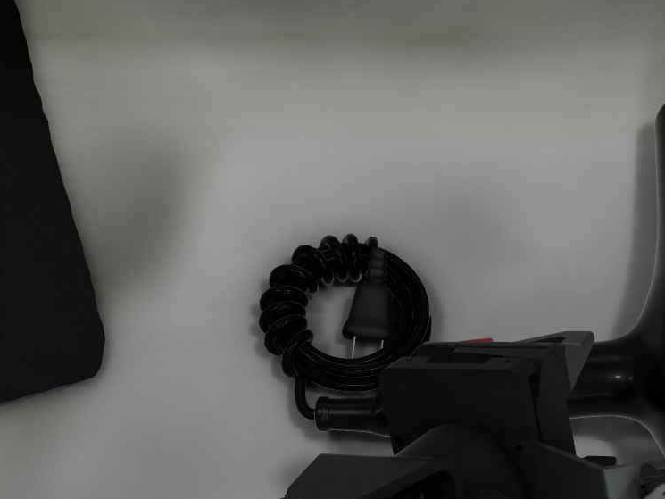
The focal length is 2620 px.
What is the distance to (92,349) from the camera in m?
1.18

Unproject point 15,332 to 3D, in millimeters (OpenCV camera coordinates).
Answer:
(-142, 37, 1175)

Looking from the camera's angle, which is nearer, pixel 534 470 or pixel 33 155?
pixel 534 470

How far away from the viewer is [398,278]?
1190 mm

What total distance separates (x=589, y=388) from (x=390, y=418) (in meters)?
0.13

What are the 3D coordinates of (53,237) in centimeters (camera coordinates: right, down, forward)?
(-12.9, -0.6, 120.7)

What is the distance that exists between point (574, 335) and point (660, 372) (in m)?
0.05

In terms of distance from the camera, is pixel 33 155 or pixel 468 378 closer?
pixel 468 378

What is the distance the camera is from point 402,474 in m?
0.95

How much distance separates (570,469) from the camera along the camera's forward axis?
98.8 cm

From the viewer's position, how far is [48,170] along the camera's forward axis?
1230mm

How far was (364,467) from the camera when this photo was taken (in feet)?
3.15

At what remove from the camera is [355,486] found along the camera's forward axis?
94.3 cm

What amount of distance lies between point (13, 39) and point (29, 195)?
0.09m

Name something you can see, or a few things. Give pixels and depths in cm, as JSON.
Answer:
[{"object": "black hair dryer", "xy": [401, 278], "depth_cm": 119.9}]

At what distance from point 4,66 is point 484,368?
36.3cm

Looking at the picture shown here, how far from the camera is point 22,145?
1235 mm

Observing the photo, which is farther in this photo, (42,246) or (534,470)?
(42,246)
